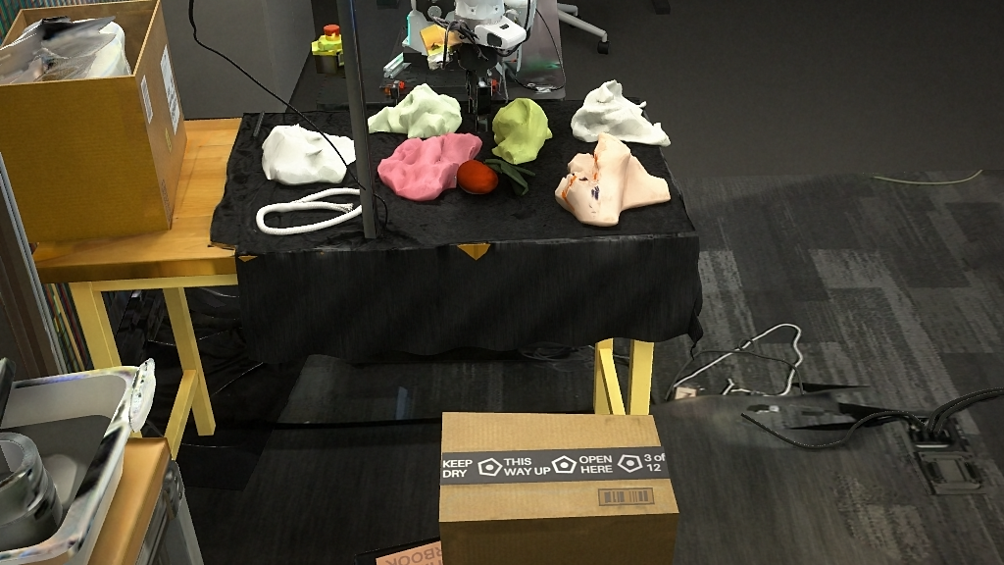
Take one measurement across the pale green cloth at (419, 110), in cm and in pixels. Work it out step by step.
Actual size ≈ 18.1 cm
Edges: (377, 113), (460, 109)
Size in pixels = √((460 − 377)² + (113 − 109)²) = 83 px
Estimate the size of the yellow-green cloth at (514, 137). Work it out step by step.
Actual size ≈ 12.9 cm
Edges: (501, 156), (538, 105)
Size in pixels = √((538 − 501)² + (156 − 105)²) = 63 px
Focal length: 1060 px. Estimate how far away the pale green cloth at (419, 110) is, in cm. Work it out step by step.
Distance from the camera = focal length × actual size ÷ size in pixels = 1060 × 18.1 ÷ 83 = 231.2 cm
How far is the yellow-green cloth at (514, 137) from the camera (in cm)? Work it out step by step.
Distance from the camera = focal length × actual size ÷ size in pixels = 1060 × 12.9 ÷ 63 = 217.0 cm
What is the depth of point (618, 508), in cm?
147.4
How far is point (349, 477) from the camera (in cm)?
268.6
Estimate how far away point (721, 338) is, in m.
3.123
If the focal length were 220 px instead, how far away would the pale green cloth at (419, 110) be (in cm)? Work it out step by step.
Distance from the camera = focal length × actual size ÷ size in pixels = 220 × 18.1 ÷ 83 = 48.0 cm
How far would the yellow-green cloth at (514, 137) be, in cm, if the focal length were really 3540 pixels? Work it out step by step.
Distance from the camera = focal length × actual size ÷ size in pixels = 3540 × 12.9 ÷ 63 = 724.9 cm
